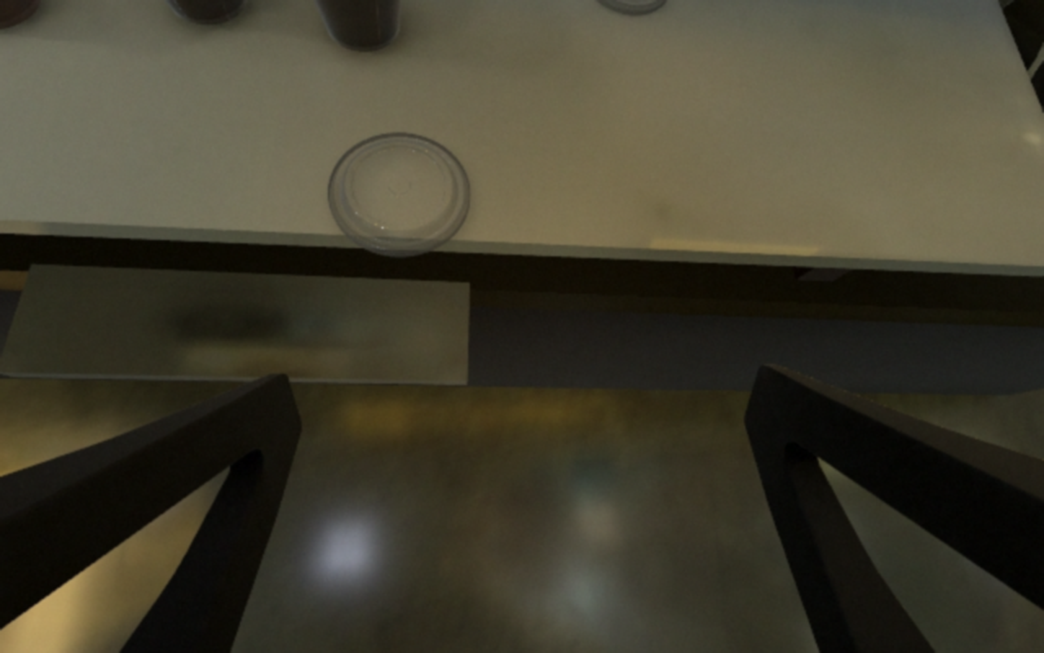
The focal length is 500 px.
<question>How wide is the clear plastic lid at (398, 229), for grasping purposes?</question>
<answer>9.2 centimeters</answer>
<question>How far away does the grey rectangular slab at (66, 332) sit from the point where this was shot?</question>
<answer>40.2 centimeters</answer>
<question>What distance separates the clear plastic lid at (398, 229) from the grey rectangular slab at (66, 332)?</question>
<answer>30.3 centimeters</answer>
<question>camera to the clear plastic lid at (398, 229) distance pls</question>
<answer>32.2 centimeters</answer>
